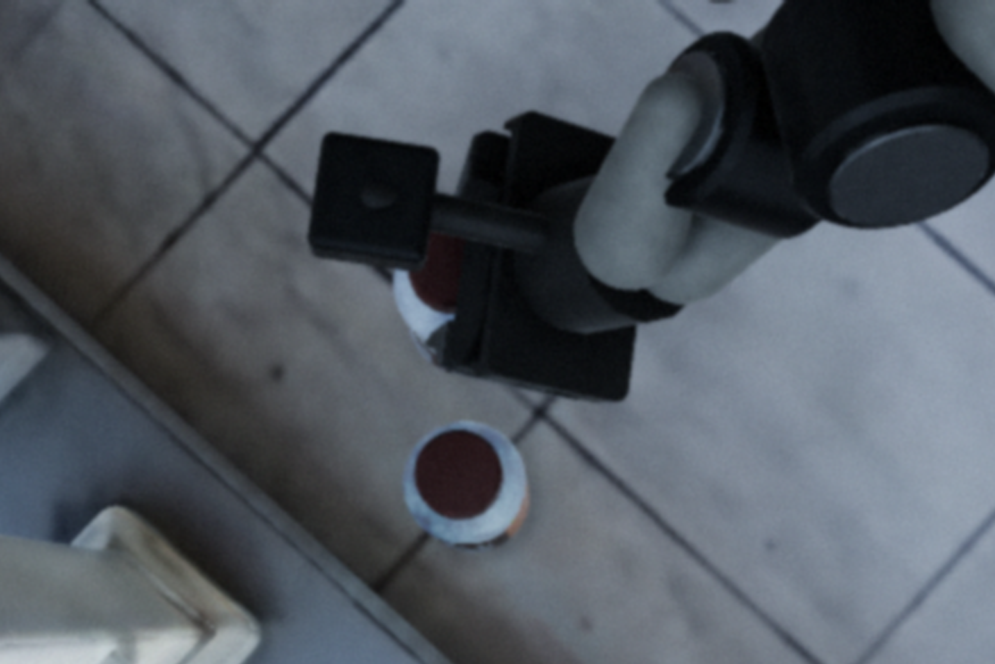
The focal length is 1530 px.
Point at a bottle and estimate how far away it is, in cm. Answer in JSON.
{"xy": [475, 492], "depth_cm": 63.9}
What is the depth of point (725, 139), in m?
0.476
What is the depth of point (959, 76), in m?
0.418
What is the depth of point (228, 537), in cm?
61.9
